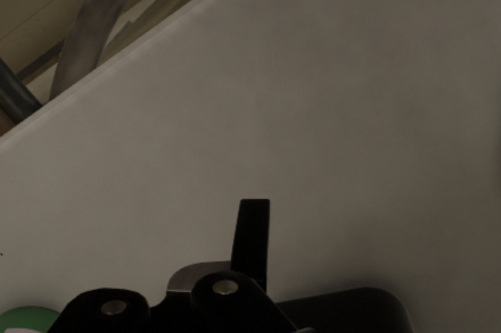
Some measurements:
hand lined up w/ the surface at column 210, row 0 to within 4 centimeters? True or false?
false

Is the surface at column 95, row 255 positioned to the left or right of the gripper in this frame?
left

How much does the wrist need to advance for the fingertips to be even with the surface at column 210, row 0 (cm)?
18.6

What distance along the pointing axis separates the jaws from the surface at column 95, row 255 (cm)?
19.8

